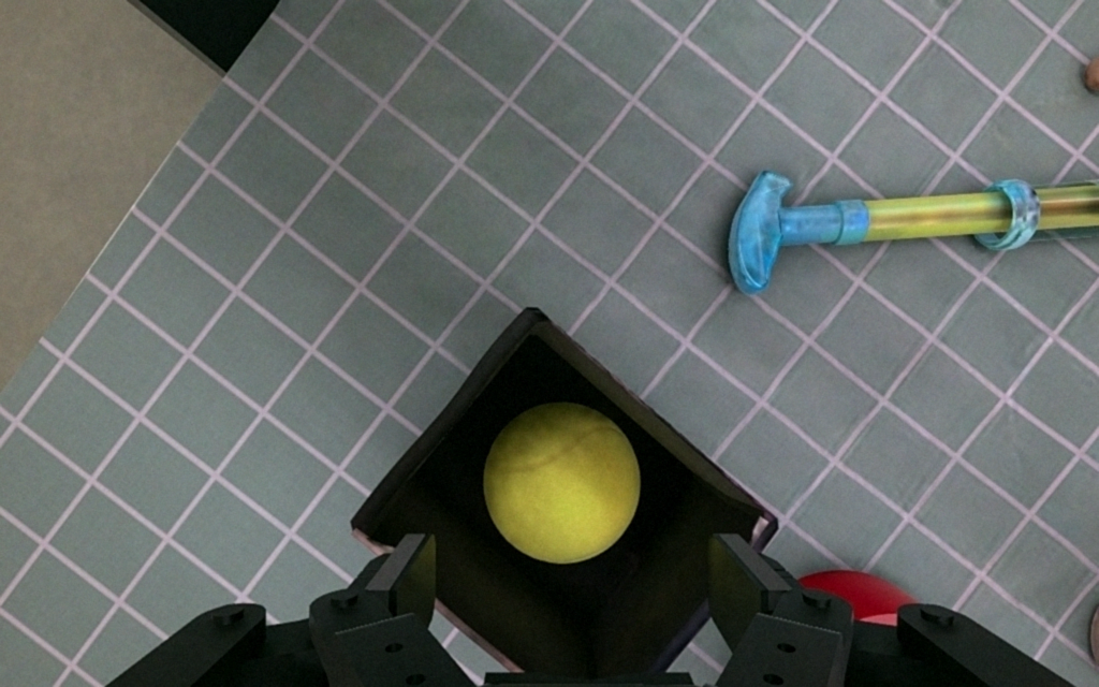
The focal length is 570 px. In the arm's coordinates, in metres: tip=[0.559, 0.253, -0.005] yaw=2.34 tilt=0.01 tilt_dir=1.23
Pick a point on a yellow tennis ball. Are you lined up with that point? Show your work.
Yellow tennis ball: at (556, 470)
Where the gripper would land: (564, 501)
Error right in the picture ≈ -0.002 m
Error up in the picture ≈ 0.011 m
Picture right, in the arm's axes = (cos(yaw), sin(yaw)) = (cos(2.34), sin(2.34)) = (-0.696, 0.718)
Picture up, in the arm's axes = (-sin(yaw), cos(yaw)) = (-0.718, -0.696)
Move = error right · picture right + error up · picture up = -0.002 · (-0.696, 0.718) + 0.011 · (-0.718, -0.696) = (-0.007, -0.009) m
Goal = tip + move = (0.559, 0.253) + (-0.007, -0.009) = (0.552, 0.244) m
Distance to move = √((-0.007)² + (-0.009)²) = 0.011 m
Lined up (within 0.02 m)? 0.011 < 0.02, so yes
